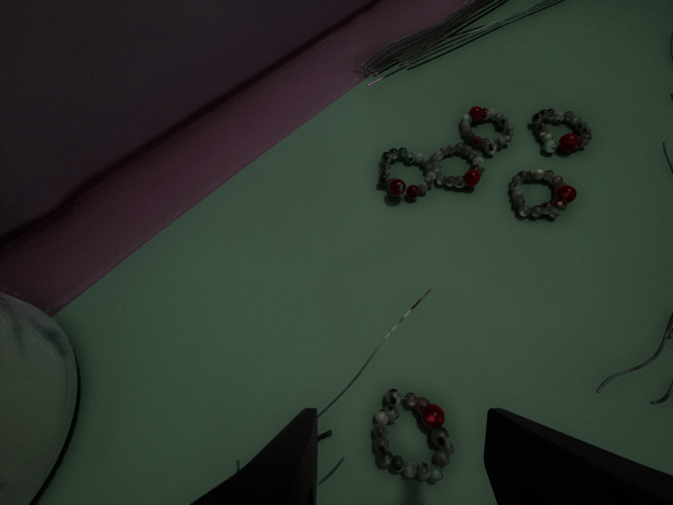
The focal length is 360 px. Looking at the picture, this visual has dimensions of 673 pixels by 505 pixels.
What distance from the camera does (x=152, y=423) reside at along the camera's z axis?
4.92 inches

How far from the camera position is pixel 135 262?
154 millimetres

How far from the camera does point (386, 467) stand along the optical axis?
11.7cm

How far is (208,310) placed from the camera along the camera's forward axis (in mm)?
143

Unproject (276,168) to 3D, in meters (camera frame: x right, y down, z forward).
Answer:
(-0.030, -0.041, 0.176)

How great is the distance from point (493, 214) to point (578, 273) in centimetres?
4.0

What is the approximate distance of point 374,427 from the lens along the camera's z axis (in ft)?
0.39

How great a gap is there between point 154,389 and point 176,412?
1.2 cm

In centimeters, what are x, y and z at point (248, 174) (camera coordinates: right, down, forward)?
(-4.3, -3.8, 17.4)

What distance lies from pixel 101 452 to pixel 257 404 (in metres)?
0.05

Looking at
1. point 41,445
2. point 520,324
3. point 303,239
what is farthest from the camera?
point 303,239

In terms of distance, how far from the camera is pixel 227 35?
175 mm

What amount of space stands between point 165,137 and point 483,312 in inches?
6.85

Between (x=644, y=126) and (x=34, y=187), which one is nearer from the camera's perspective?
(x=34, y=187)

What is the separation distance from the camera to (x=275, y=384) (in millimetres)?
130

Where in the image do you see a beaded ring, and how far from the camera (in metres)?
[430,417], 0.116 metres

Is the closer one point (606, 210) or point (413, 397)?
point (413, 397)

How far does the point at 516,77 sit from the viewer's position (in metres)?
0.20
